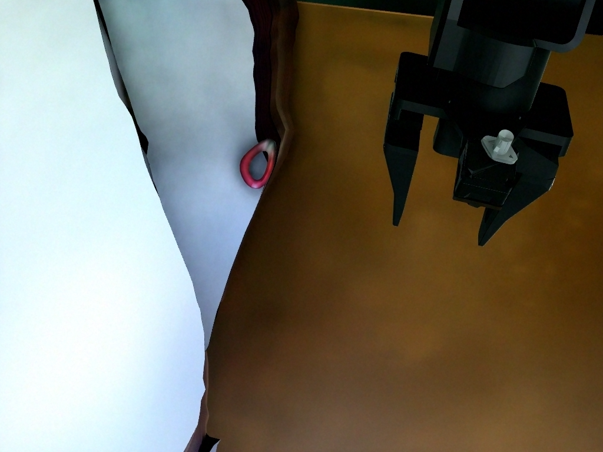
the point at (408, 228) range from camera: 76.8 cm
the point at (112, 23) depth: 68.9 cm
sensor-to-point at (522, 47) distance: 48.2 cm
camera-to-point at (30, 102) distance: 57.1 cm
